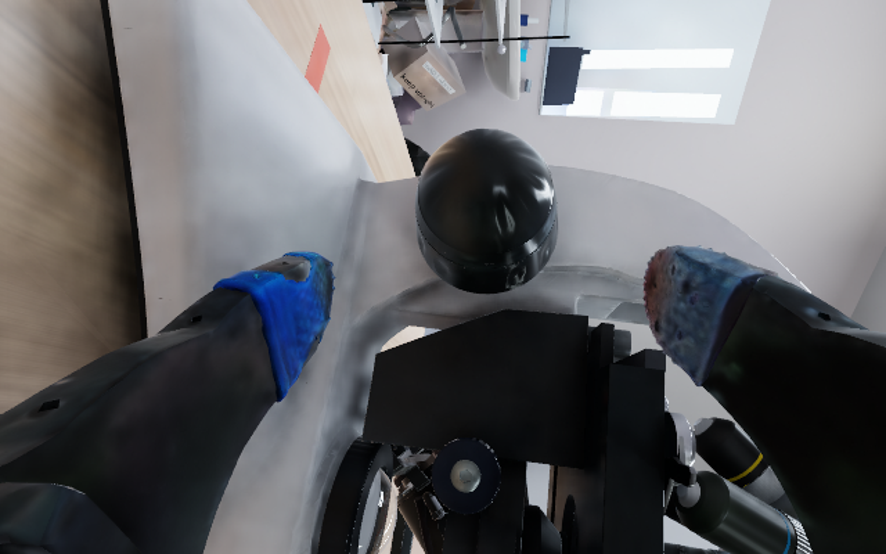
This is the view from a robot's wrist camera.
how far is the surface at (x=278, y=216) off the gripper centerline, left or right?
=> Estimate: 7.3 centimeters left.
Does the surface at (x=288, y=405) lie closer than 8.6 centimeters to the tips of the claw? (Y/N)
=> N
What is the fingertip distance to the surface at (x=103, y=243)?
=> It's 13.0 centimeters.
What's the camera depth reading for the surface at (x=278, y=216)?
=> The camera is 17.4 centimeters from the surface at (x=278, y=216).
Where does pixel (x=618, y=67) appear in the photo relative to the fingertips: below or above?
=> Pixel (x=618, y=67) appears above the fingertips in the photo.
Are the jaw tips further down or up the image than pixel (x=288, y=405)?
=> In the image, the jaw tips appear further up.
